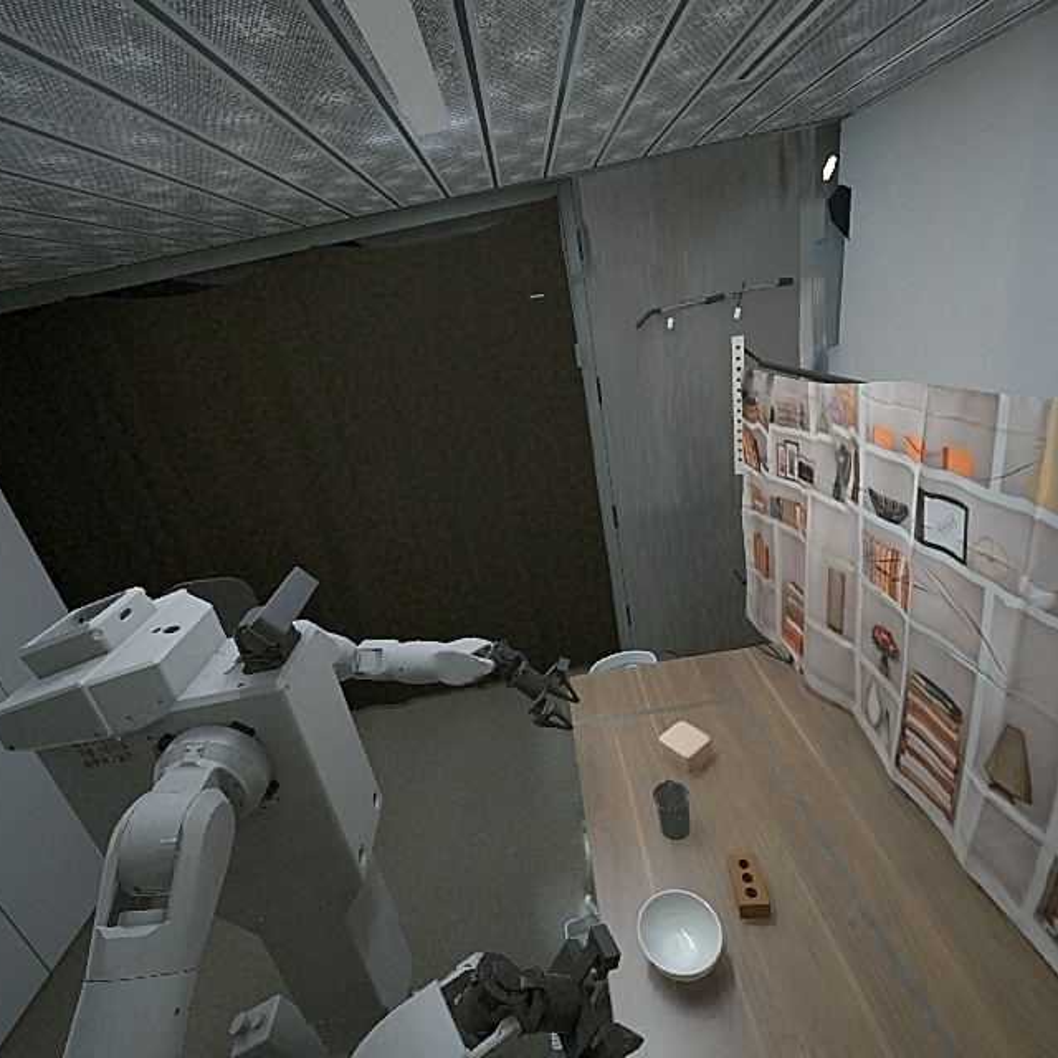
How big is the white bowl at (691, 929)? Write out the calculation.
Actual size ~ 14.5 cm
Edges: (651, 962), (709, 905)
Apparent size = sqrt((709 - 651)**2 + (962 - 905)**2) = 81 px
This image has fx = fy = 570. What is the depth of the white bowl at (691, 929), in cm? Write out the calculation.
Depth = focal length * actual size / apparent size = 570 * 14.5 / 81 = 102.0 cm
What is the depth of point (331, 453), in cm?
268.7
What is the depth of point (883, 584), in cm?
116.3
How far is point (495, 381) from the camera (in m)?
2.61
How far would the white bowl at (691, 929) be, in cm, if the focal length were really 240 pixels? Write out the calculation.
Depth = focal length * actual size / apparent size = 240 * 14.5 / 81 = 43.0 cm
